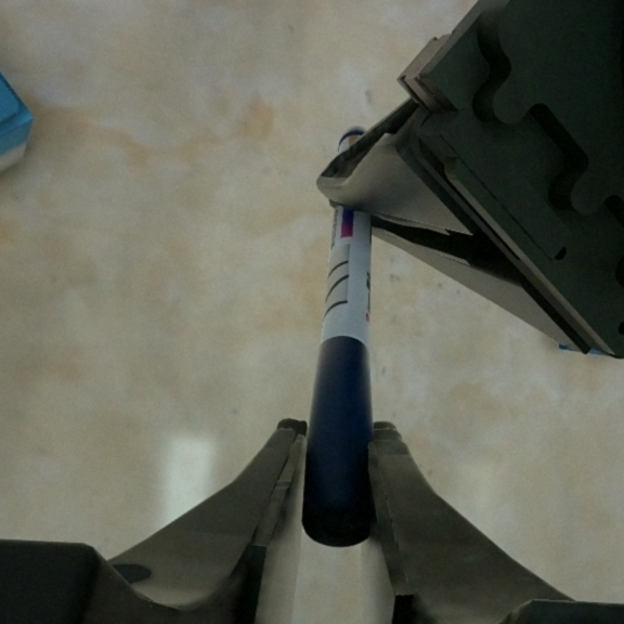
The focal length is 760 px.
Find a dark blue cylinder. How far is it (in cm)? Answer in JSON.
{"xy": [341, 418], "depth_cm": 13.1}
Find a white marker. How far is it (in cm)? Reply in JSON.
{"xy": [343, 293], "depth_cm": 16.1}
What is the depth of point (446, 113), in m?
0.114
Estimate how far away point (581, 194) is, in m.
0.115
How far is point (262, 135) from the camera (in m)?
0.312
